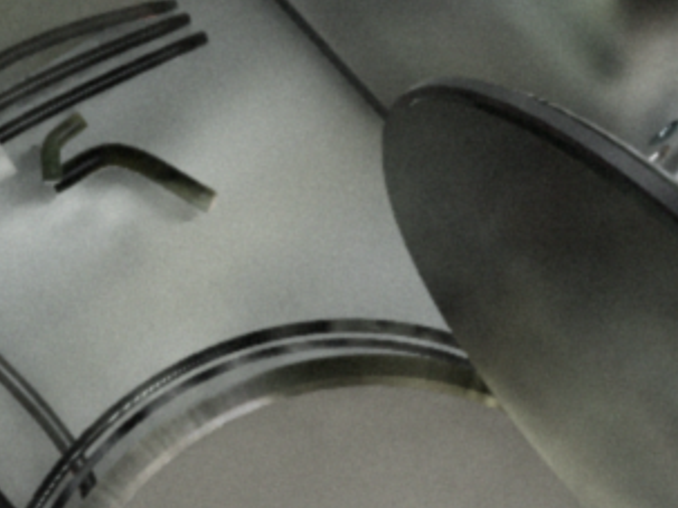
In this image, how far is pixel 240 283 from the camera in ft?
1.609

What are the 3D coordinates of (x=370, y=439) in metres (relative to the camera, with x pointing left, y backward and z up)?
(-0.007, -0.261, -0.040)

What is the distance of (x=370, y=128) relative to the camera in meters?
0.523

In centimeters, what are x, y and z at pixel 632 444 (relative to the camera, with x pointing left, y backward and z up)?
(-3.9, -15.9, -2.5)

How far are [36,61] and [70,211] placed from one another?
74mm

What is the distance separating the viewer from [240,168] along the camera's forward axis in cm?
51.4

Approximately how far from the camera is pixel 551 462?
0.200 m

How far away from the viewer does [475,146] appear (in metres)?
0.137

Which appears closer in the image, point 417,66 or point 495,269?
point 495,269

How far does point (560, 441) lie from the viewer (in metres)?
0.188

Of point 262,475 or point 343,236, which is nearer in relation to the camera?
point 262,475

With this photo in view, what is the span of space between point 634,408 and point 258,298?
345mm

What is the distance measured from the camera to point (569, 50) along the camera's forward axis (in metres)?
0.389

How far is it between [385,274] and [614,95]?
13.8 cm

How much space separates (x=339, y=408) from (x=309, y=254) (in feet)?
0.864

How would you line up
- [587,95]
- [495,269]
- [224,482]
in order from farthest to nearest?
1. [587,95]
2. [224,482]
3. [495,269]

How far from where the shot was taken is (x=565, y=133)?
118mm

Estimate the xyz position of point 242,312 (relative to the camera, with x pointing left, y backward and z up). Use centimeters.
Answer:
(3.8, -48.5, -2.3)

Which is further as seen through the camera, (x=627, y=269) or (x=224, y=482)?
(x=224, y=482)

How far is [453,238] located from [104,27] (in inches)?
15.37

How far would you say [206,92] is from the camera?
532 millimetres

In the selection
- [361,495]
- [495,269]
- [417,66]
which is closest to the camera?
[495,269]
